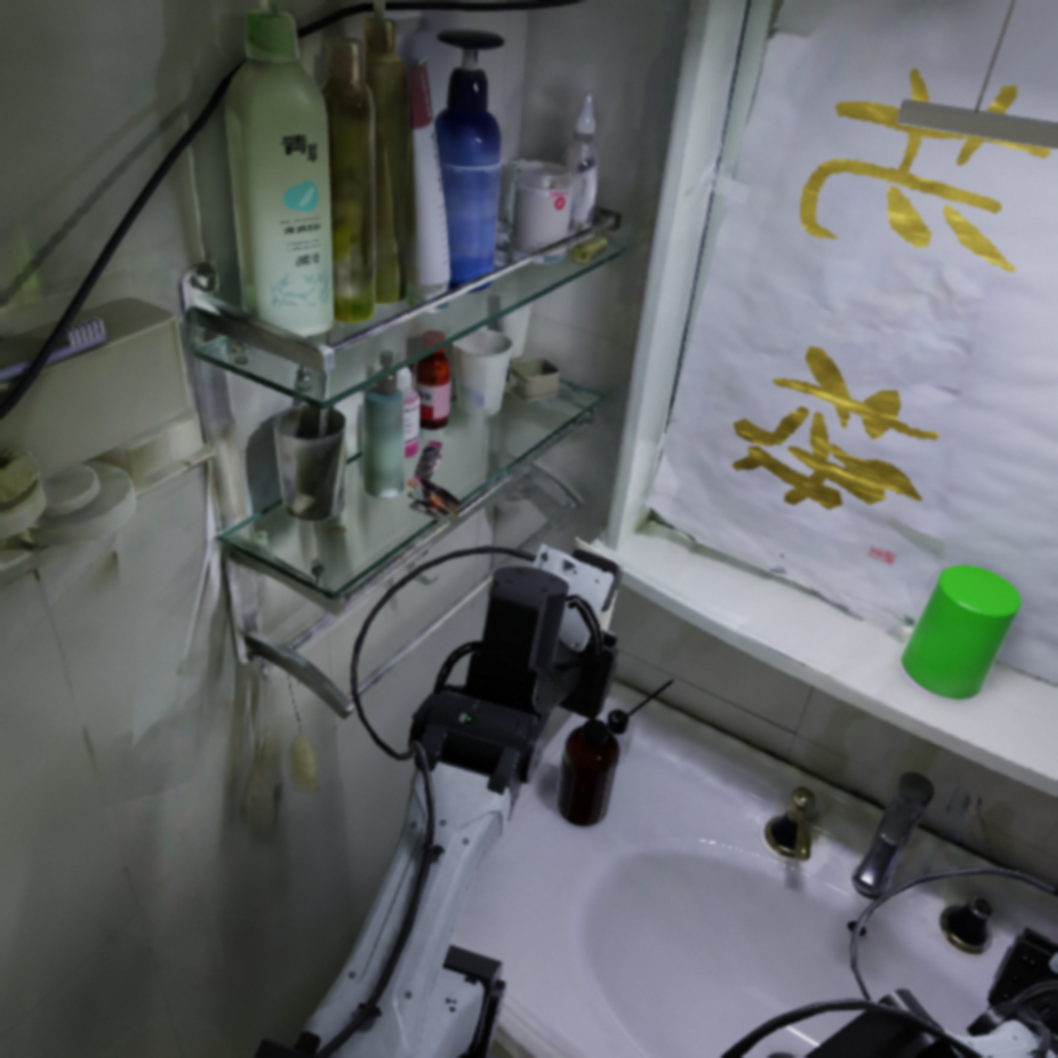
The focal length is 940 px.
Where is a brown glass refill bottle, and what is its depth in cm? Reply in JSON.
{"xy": [587, 794], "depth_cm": 116.3}
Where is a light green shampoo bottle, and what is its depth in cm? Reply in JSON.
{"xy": [288, 136], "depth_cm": 67.4}
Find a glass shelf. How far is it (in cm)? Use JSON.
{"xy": [514, 433], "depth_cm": 104.0}
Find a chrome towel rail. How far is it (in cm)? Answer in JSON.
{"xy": [288, 660], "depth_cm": 91.7}
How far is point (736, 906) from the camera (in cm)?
121.3
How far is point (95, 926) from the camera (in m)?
0.917
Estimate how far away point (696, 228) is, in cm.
95.5
